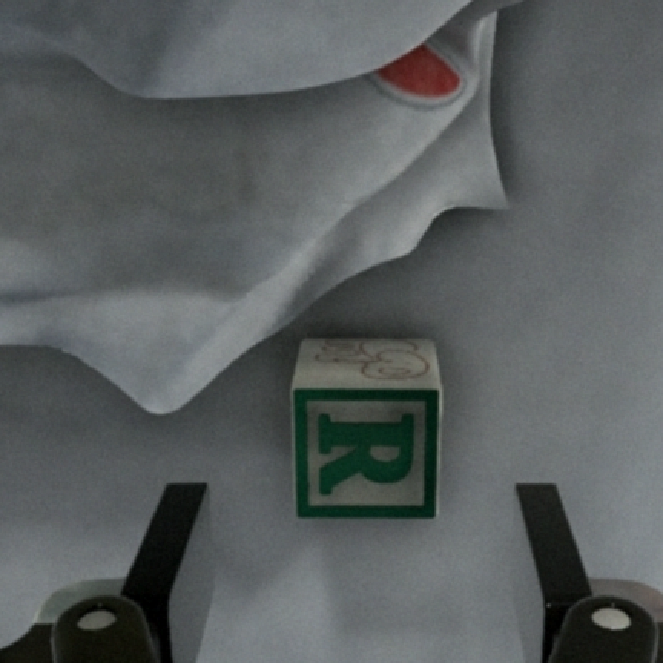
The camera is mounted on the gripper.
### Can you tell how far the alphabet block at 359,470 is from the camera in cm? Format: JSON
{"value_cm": 20.2}

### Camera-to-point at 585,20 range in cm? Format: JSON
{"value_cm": 20.2}

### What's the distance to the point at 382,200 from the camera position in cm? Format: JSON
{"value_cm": 19.5}

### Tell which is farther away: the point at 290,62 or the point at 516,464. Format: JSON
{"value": "point at 516,464"}

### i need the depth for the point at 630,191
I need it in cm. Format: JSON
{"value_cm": 21.3}

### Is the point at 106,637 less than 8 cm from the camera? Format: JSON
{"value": false}

